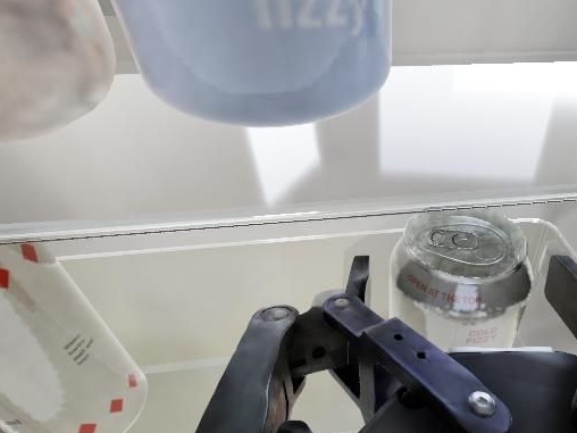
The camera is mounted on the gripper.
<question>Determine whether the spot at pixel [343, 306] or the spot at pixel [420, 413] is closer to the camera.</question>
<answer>the spot at pixel [420, 413]</answer>
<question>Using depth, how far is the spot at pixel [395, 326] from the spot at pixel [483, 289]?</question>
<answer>about 0.055 m</answer>
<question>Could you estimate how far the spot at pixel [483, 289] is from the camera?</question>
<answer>about 0.120 m</answer>
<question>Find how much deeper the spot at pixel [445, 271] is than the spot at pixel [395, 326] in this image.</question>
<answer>about 0.041 m</answer>
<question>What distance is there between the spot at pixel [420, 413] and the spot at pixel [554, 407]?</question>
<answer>about 0.030 m</answer>
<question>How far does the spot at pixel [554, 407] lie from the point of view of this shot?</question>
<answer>about 0.063 m</answer>
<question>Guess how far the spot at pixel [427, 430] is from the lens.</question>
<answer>about 0.067 m</answer>
